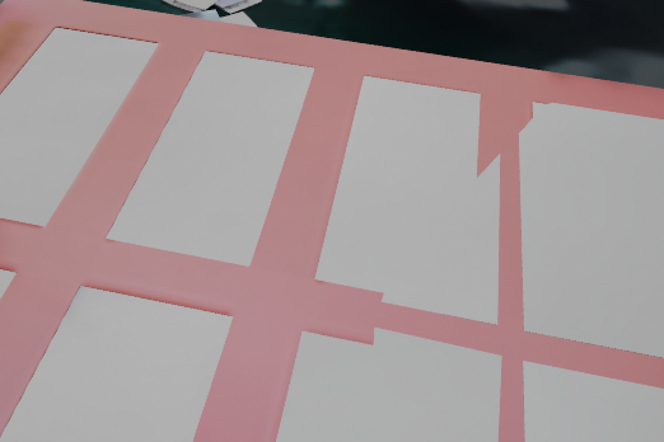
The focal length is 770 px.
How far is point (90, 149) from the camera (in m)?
0.30
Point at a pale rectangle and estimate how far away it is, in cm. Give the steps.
Position in the image: (251, 118)
Edge pixels: (160, 136), (279, 176)
Size in pixels = √((279 - 160)² + (176 - 136)²) = 126 px
Physical size ≈ 5.2 cm
Depth = focal length × physical size / size in pixels = 770 × 5.2 / 126 = 31.8 cm
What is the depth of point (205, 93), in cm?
33.1
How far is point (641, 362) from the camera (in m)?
0.24
